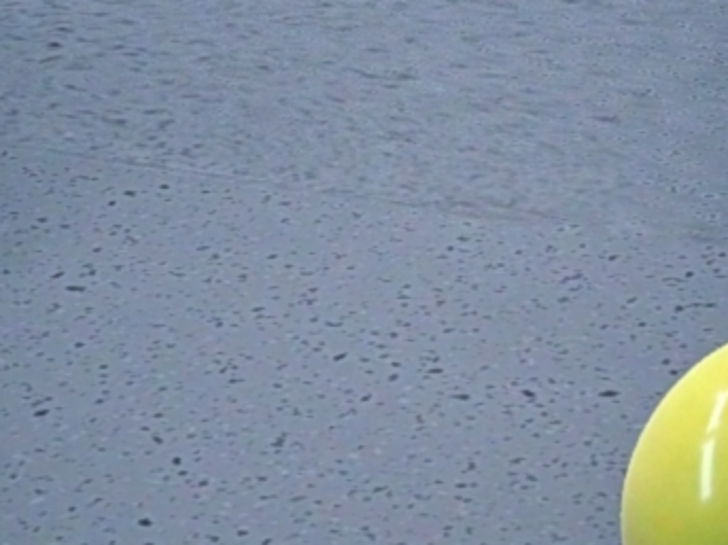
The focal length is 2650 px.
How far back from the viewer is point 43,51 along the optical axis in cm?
71.5

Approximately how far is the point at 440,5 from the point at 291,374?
0.762ft

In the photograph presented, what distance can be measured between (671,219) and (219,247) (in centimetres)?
10.4

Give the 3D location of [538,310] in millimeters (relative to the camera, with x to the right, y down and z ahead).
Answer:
(37, 8, 567)

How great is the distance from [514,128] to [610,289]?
3.81 inches

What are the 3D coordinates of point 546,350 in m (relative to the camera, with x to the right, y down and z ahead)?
(0.038, 0.016, 0.549)

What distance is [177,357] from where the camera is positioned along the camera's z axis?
0.55 metres

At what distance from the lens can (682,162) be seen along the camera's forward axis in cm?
64.2

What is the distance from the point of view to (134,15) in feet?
2.43

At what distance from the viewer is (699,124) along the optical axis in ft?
2.18

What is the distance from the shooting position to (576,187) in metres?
0.63

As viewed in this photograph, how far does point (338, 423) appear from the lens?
52.1 centimetres

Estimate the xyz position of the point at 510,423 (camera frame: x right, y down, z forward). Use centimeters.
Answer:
(2.9, 3.0, 52.0)

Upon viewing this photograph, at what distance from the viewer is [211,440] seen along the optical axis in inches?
20.26

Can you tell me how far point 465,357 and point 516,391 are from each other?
1.8 cm

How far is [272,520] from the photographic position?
1.595ft
